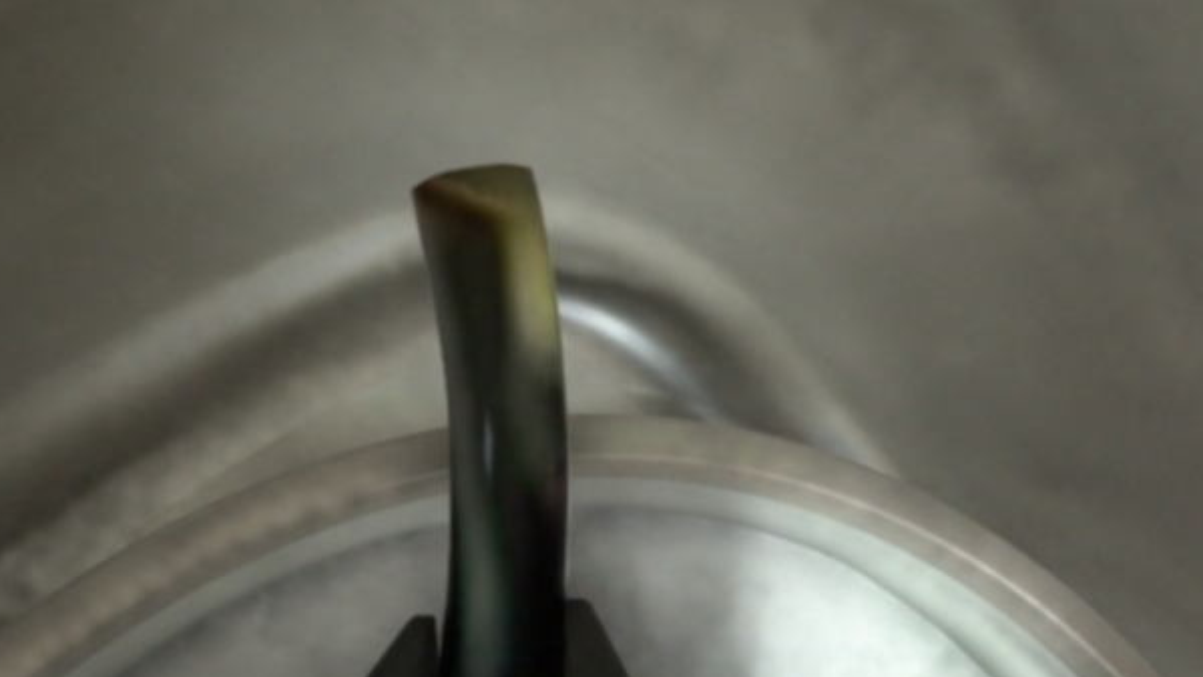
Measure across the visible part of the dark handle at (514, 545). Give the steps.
Physical size ≈ 1.5 cm
Edges: (448, 548), (568, 543)
Apparent size = √((568 − 448)² + (548 − 543)²) = 120 px
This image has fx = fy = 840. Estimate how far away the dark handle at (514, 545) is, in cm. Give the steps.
Distance = focal length × physical size / apparent size = 840 × 1.5 / 120 = 10.5 cm
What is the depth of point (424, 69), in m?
0.155
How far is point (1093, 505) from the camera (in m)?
0.176
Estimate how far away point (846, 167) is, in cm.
16.9
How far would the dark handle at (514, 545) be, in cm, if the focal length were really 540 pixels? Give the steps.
Distance = focal length × physical size / apparent size = 540 × 1.5 / 120 = 6.8 cm
